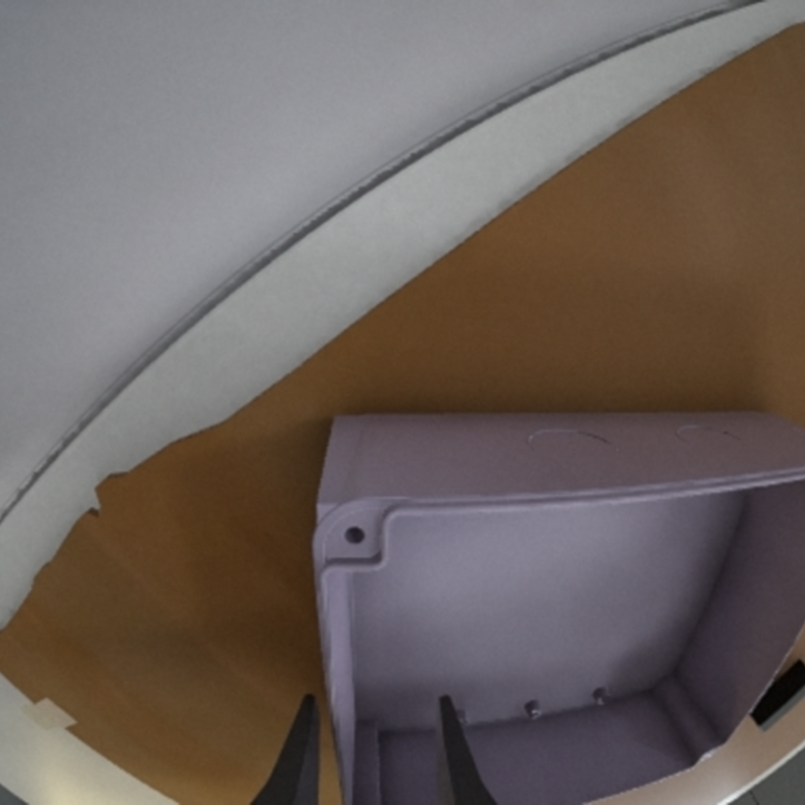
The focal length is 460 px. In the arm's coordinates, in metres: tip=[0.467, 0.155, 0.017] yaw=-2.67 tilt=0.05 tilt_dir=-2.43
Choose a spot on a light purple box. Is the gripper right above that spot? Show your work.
Light purple box: pixel (657, 625)
Going straight down, the gripper lands at: (374, 617)
Gap right in the image ≈ 0.115 m
Gap up in the image ≈ -0.024 m
Image right, in the arm's axes = (cos(yaw), sin(yaw)) = (cos(-2.67), sin(-2.67)) = (-0.891, -0.454)
Image up, in the arm's axes = (-sin(yaw), cos(yaw)) = (0.454, -0.891)
Move = gap right × image right + gap up × image up = 0.115 × (-0.891, -0.454) + (-0.024) × (0.454, -0.891) = (-0.113, -0.031) m
Goal = tip + move = (0.467, 0.155) + (-0.113, -0.031) = (0.354, 0.124) m
Length of the move = √((-0.113)² + (-0.031)²) = 0.117 m
Lined up (within 0.02 m)? 0.117 ≥ 0.02, so no
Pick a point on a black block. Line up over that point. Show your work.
Black block: pixel (793, 692)
Going straight down, the gripper lands at: (374, 617)
Gap right in the image ≈ 0.263 m
Gap up in the image ≈ -0.121 m
Image right, in the arm's axes = (cos(yaw), sin(yaw)) = (cos(-2.67), sin(-2.67)) = (-0.891, -0.454)
Image up, in the arm's axes = (-sin(yaw), cos(yaw)) = (0.454, -0.891)
Move = gap right × image right + gap up × image up = 0.263 × (-0.891, -0.454) + (-0.121) × (0.454, -0.891) = (-0.289, -0.012) m
Goal = tip + move = (0.467, 0.155) + (-0.289, -0.012) = (0.178, 0.143) m
Length of the move = √((-0.289)² + (-0.012)²) = 0.289 m
Lined up before moving (within 0.02 m)? 0.289 ≥ 0.02, so no
